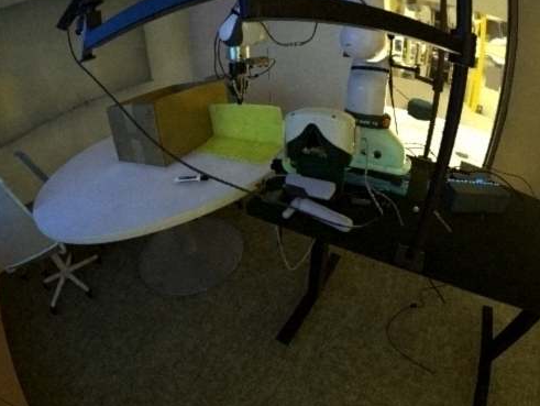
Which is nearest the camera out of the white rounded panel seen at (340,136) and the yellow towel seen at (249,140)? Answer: white rounded panel
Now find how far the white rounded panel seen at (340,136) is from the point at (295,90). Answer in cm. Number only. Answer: 222.4
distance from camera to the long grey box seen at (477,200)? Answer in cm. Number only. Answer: 52.8
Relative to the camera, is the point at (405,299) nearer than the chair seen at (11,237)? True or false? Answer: false
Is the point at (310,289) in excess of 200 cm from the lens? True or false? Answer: false
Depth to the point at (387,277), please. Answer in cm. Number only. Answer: 127.8
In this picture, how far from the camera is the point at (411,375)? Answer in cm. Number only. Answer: 79.2
